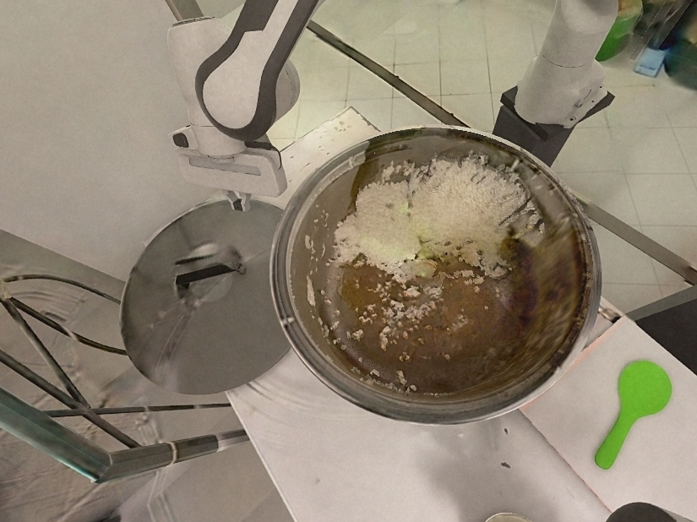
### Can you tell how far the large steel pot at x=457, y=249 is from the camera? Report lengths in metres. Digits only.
0.675

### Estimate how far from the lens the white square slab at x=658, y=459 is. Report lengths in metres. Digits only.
0.493

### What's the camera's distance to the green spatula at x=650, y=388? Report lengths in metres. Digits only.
0.531

